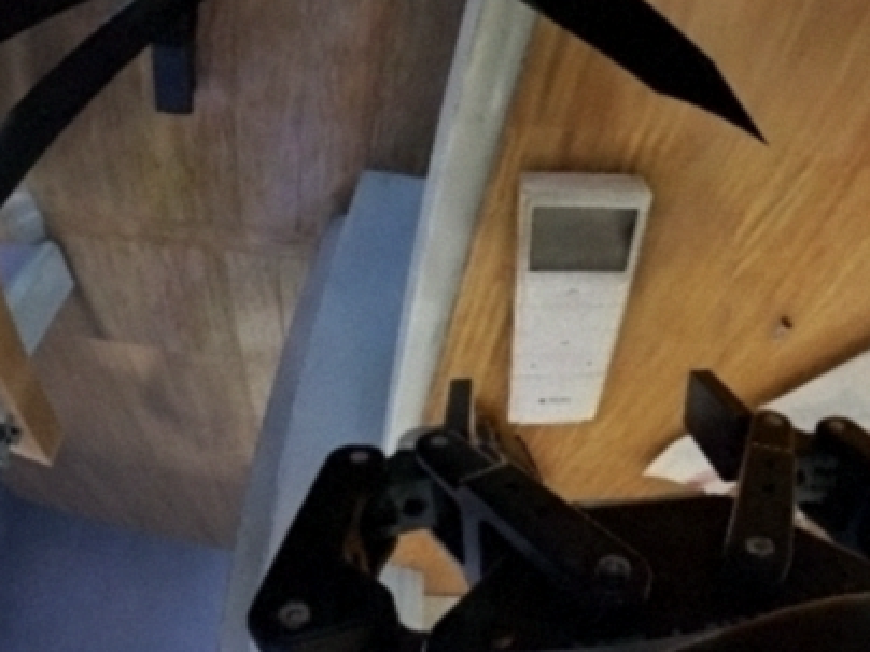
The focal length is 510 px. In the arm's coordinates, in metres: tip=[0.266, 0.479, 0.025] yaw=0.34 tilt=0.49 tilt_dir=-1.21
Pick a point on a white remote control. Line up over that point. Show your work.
White remote control: pixel (545, 381)
Going straight down, the gripper lands at: (566, 318)
Gap right in the image ≈ -0.005 m
Gap up in the image ≈ -0.038 m
Image right, in the arm's axes = (cos(yaw), sin(yaw)) = (cos(0.34), sin(0.34)) = (0.943, 0.333)
Image up, in the arm's axes = (-sin(yaw), cos(yaw)) = (-0.333, 0.943)
Move = gap right · image right + gap up · image up = -0.005 · (0.943, 0.333) + (-0.038) · (-0.333, 0.943) = (0.008, -0.037) m
Target = tip + move = (0.266, 0.479) + (0.008, -0.037) = (0.274, 0.442) m
Length of the move = √(0.008² + (-0.037)²) = 0.038 m
Already lined up (within 0.02 m)? 0.038 ≥ 0.02, so no
